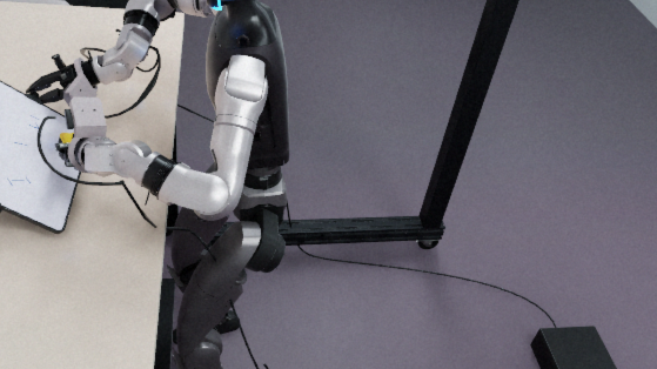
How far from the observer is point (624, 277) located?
2335 millimetres

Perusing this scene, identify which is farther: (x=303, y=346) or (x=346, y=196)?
(x=346, y=196)

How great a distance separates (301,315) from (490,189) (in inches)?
39.64

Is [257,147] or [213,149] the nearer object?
[213,149]

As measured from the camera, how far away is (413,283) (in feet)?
7.16

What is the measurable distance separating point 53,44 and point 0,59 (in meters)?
0.13

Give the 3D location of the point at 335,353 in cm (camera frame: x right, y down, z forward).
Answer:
(2.1, 50.0, 193.9)

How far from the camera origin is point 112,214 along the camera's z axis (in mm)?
1181

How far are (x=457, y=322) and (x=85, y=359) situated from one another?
1.37m

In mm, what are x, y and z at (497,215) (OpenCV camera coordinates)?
(646, 119, 2492)

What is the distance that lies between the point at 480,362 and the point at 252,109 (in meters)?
1.28

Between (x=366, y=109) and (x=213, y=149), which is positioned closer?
(x=213, y=149)

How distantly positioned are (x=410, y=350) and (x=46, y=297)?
4.002 feet

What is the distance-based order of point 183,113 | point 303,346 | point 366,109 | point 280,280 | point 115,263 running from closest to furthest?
point 115,263, point 303,346, point 280,280, point 183,113, point 366,109

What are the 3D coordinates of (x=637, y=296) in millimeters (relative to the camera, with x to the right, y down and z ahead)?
(1078, 391, 2275)

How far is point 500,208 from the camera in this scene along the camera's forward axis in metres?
2.52

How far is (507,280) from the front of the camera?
2.25 meters

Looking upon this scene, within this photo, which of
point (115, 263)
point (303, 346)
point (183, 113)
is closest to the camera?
point (115, 263)

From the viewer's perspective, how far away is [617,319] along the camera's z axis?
7.171 feet

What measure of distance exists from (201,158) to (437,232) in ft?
3.09

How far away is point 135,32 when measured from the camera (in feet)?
4.21

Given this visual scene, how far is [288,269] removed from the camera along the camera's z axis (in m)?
2.15

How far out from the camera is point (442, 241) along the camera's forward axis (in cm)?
234.8
